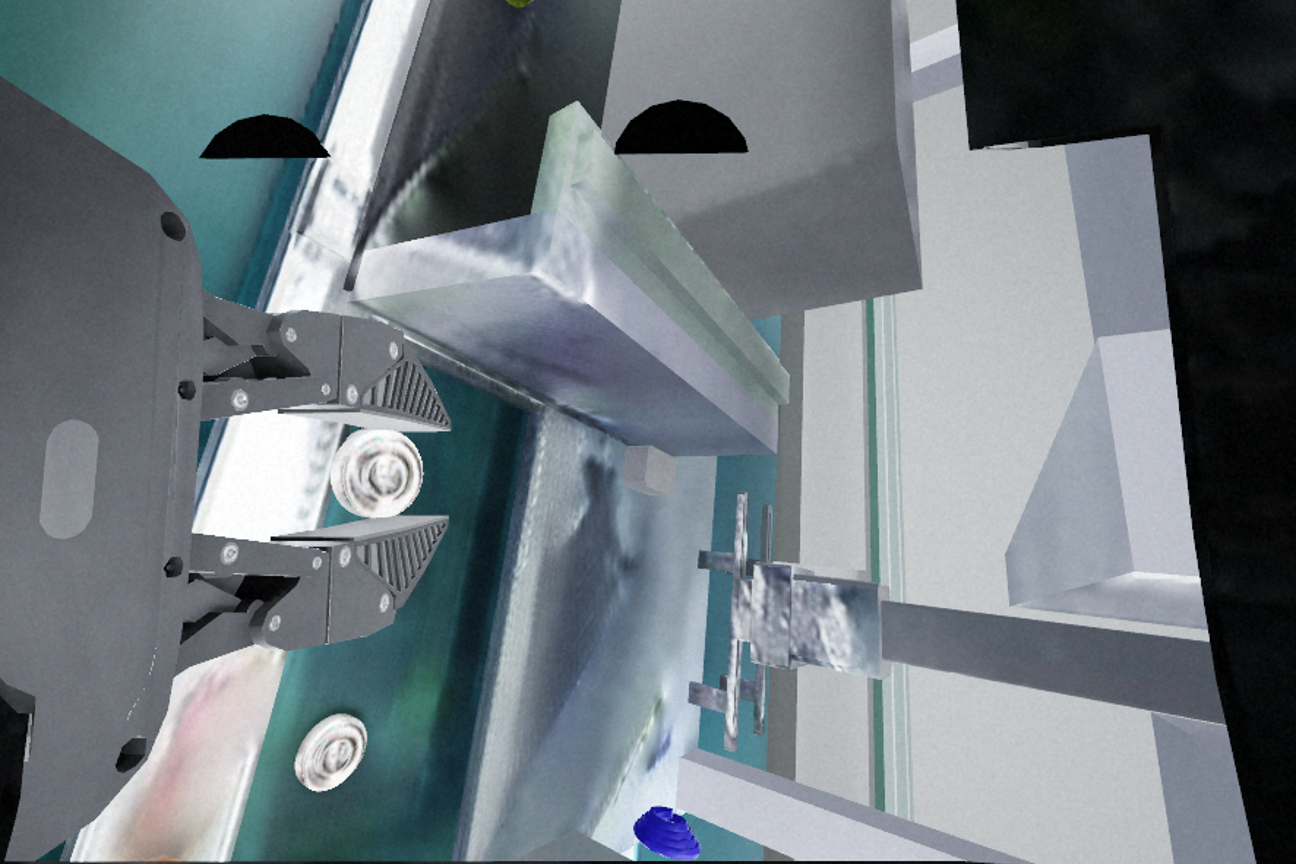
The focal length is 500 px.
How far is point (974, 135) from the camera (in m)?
0.021
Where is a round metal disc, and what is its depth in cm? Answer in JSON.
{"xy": [364, 483], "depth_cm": 19.0}
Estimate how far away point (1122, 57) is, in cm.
1.5
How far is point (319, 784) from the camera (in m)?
0.264
